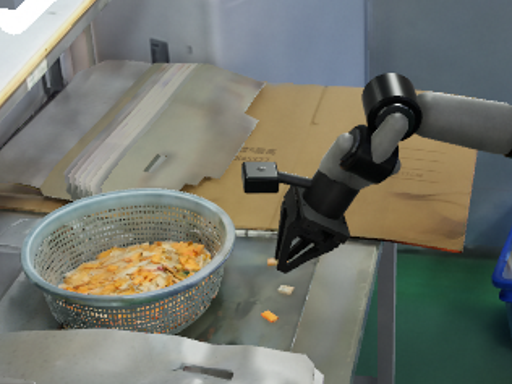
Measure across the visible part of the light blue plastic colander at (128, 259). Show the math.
Physical size ≈ 25.9 cm
Edge pixels: (19, 254), (223, 264)
Apparent size = √((223 − 19)² + (264 − 254)²) = 204 px
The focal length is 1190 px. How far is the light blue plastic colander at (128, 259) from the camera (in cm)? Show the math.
Depth = focal length × physical size ÷ apparent size = 1190 × 25.9 ÷ 204 = 151.1 cm
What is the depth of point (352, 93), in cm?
203.8
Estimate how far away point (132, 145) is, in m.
1.846
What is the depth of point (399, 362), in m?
2.648
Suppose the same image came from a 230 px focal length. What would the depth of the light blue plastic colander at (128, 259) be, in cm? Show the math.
Depth = focal length × physical size ÷ apparent size = 230 × 25.9 ÷ 204 = 29.2 cm
